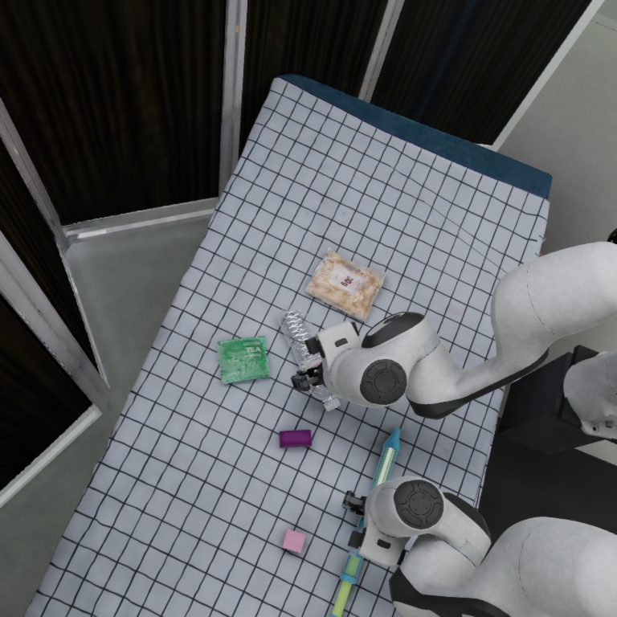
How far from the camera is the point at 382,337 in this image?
1.043 meters

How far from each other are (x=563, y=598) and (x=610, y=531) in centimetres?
132.0

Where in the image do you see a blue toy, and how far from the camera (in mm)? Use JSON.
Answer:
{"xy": [349, 574], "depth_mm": 1226}

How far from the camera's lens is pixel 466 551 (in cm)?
97.5

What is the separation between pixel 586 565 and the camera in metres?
0.685

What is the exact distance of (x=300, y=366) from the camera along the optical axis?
1.340m

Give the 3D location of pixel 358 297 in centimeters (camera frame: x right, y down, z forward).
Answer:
(10.5, -2.3, 141.4)

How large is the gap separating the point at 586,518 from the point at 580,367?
67.6cm

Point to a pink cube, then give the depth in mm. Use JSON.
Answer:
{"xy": [291, 544], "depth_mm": 1226}

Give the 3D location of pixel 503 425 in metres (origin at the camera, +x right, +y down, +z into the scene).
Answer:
(0.485, 0.291, 1.681)

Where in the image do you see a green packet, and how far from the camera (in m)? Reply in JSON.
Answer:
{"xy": [232, 359], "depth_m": 1.351}

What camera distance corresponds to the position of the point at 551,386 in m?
1.480

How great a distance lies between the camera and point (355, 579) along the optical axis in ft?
4.025

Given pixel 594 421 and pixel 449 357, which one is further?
pixel 594 421

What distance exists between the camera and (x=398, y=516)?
3.141ft

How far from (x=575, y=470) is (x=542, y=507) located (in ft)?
0.487

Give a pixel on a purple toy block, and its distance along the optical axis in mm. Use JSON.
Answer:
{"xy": [299, 442], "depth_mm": 1288}

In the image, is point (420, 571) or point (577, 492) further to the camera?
point (577, 492)

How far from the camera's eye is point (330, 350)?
112.2cm

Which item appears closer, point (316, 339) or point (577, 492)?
point (316, 339)

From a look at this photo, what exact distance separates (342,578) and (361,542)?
7.47 inches
